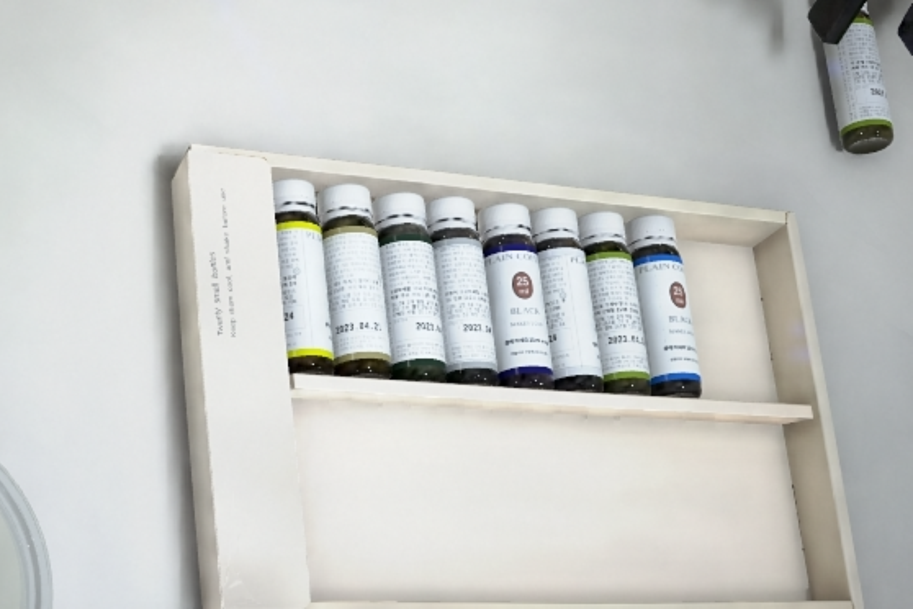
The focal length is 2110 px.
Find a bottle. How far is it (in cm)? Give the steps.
Pixel: (848, 58)
Edges: (831, 89), (883, 79)
Apparent size = sqrt((883 - 831)^2 + (89 - 79)^2) = 53 px
True size ≈ 2.4 cm
Depth = focal length * true size / apparent size = 2110 * 2.4 / 53 = 95.5 cm
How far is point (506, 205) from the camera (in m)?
0.87
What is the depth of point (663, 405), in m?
0.86
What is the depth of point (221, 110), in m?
0.86
